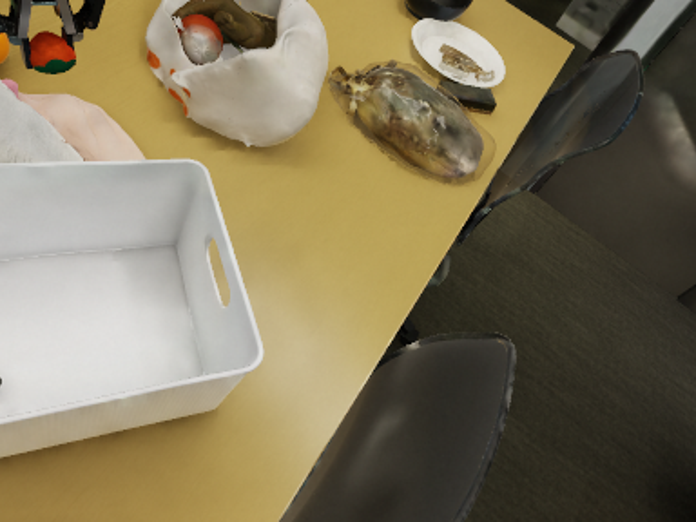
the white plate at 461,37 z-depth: 141 centimeters.
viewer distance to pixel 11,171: 64 centimeters.
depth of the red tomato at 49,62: 66 centimeters.
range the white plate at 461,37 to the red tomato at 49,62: 101 centimeters.
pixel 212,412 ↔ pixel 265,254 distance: 25 centimeters.
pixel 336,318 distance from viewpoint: 86 centimeters.
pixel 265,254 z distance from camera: 88 centimeters.
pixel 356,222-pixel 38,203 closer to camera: Pixel 38,203.
